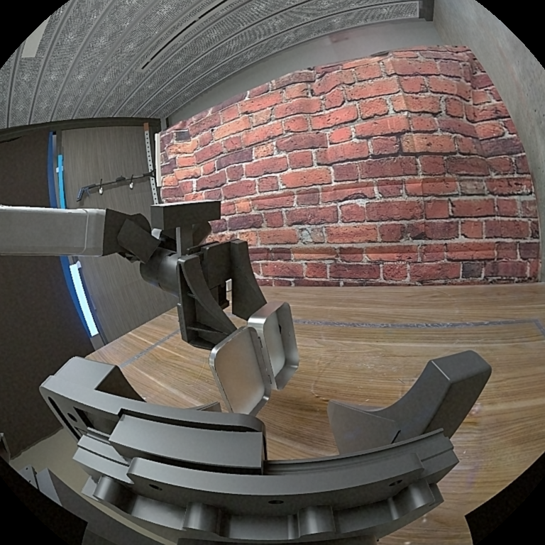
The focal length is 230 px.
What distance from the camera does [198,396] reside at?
40.4 cm

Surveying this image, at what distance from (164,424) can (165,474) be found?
0.47 inches

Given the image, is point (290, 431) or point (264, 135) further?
point (264, 135)

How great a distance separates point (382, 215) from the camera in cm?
67.8

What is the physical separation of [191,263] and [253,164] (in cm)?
76.1

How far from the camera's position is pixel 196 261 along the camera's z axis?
0.219 metres

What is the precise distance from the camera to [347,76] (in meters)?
0.557

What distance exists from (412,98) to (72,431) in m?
0.878

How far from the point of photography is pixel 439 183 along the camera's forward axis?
55.9cm

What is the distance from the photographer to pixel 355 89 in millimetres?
564

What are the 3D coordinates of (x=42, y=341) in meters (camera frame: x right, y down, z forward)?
(-1.692, 0.510, 1.077)

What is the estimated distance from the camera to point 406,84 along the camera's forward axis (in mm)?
472

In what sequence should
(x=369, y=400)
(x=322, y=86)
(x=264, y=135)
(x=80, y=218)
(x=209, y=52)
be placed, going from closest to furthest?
(x=80, y=218) < (x=369, y=400) < (x=322, y=86) < (x=264, y=135) < (x=209, y=52)

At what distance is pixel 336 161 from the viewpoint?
0.705 m

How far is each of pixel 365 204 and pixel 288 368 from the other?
0.609 meters

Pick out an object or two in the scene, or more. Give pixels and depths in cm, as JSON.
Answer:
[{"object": "silver hinged tin", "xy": [248, 349], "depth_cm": 21.6}]

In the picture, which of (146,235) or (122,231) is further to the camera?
(146,235)

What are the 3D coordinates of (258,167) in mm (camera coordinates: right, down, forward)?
(-54, -405, 844)
